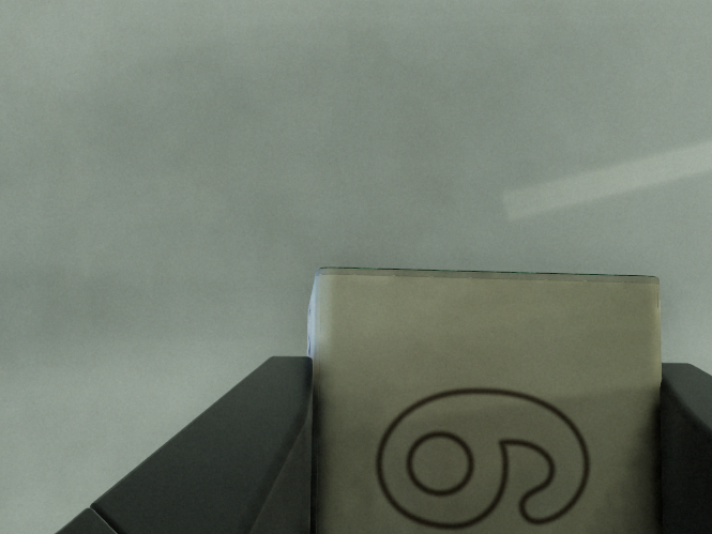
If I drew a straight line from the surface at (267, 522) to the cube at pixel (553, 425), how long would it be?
~3.1 cm.
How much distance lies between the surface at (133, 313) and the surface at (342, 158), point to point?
~3.7 cm.
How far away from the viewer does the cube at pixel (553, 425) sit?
~9.9 cm.
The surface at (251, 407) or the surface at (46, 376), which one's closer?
The surface at (251, 407).
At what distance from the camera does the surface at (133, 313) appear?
~16.9 cm.
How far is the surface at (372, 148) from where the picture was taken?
~17.1 cm.
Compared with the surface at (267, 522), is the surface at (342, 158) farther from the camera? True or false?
True.
